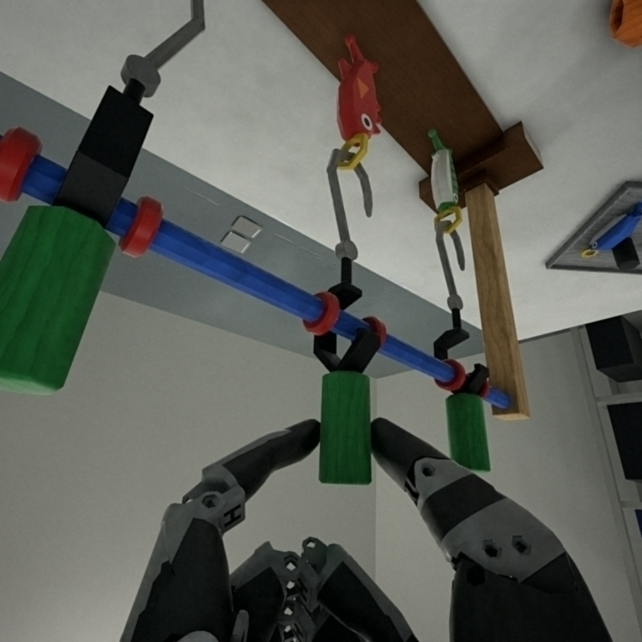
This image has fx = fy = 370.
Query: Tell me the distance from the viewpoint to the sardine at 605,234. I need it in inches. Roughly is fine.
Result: 13 in.
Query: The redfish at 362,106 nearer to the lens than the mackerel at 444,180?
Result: Yes.
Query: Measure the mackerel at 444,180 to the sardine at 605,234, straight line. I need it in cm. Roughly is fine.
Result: 22 cm.
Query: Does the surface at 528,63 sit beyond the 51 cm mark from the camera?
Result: No.
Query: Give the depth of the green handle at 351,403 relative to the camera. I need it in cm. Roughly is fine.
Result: 12 cm.
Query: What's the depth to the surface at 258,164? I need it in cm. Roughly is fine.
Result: 31 cm.
